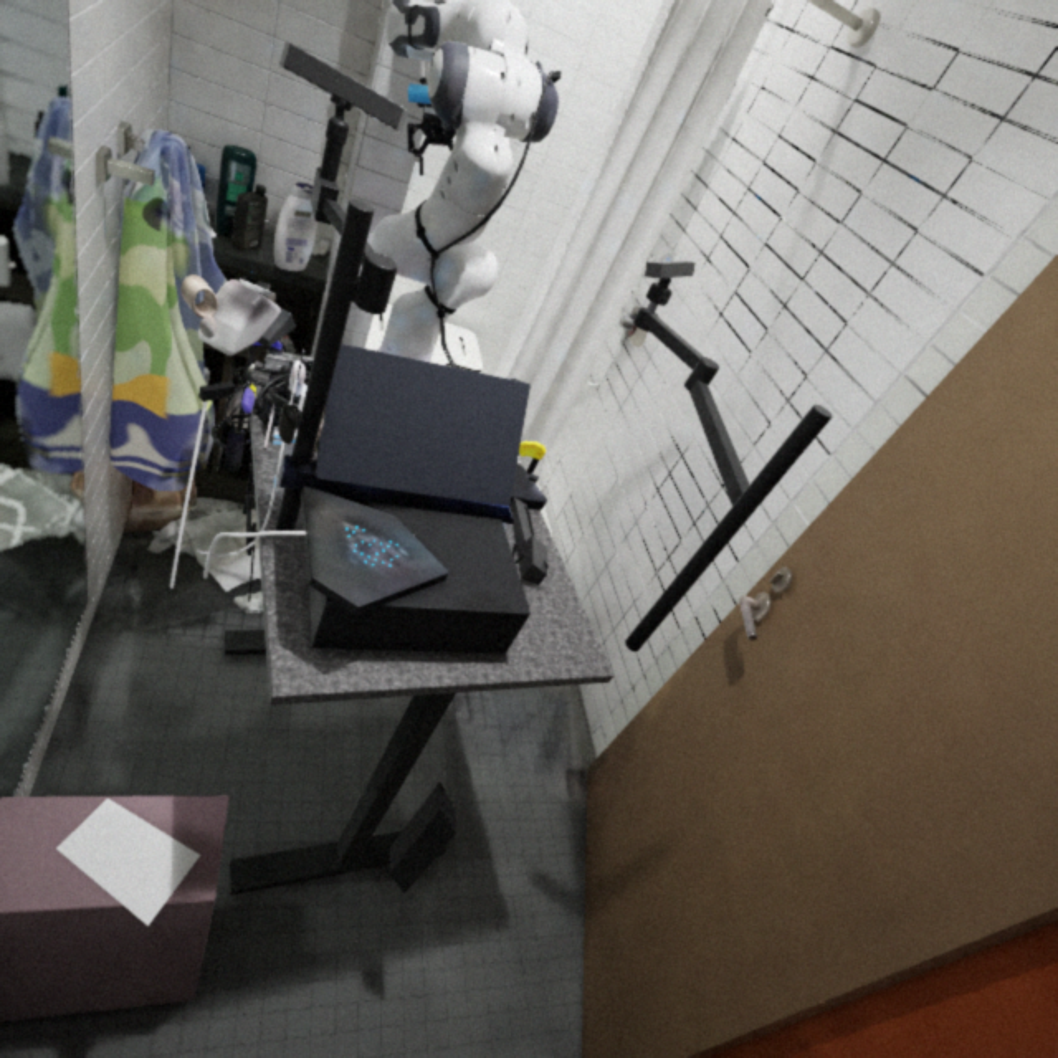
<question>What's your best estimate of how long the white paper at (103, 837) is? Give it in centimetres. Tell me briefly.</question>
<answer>Roughly 20 cm.</answer>
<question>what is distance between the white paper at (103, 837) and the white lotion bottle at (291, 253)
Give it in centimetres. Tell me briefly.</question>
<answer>~144 cm</answer>
